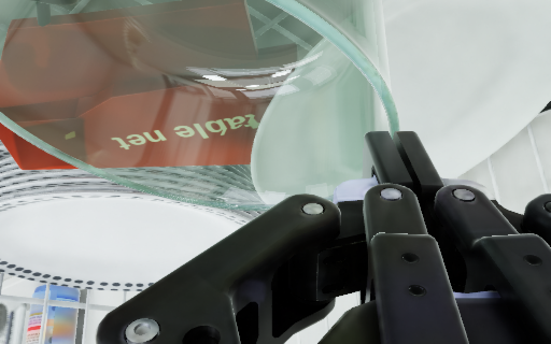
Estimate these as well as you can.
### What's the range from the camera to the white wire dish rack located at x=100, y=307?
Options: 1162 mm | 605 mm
605 mm

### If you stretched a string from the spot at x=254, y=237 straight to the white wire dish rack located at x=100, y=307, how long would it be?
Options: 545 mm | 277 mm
545 mm

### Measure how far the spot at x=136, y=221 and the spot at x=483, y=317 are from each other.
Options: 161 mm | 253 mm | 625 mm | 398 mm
398 mm

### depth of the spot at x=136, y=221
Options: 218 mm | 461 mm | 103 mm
461 mm

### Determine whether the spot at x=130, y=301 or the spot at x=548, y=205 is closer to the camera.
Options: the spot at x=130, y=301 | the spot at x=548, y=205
the spot at x=130, y=301

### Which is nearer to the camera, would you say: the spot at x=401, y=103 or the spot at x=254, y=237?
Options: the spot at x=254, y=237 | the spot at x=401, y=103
the spot at x=254, y=237

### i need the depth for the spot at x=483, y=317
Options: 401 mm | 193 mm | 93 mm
93 mm

